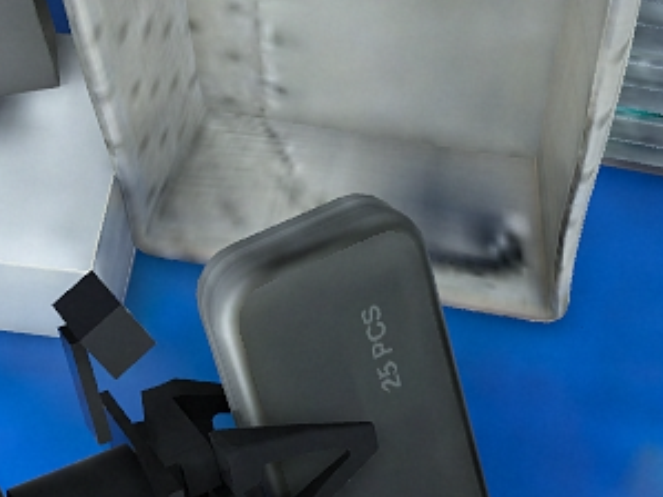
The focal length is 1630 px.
Of pixel (313, 473) and pixel (227, 156), the more distant from the viewpoint is pixel (227, 156).
Of pixel (7, 320) and the dark grey case @ (267, 300), the more distant from the viewpoint is pixel (7, 320).
Pixel (98, 27) has a depth from the camera of 74.2 centimetres.
A string stretched from the dark grey case @ (267, 300) to pixel (322, 387) would measure 5.0 centimetres.
The segment joining pixel (227, 156) and pixel (158, 409) has a length of 24.6 centimetres.
Pixel (7, 320) and pixel (313, 473) are 25.4 centimetres apart.
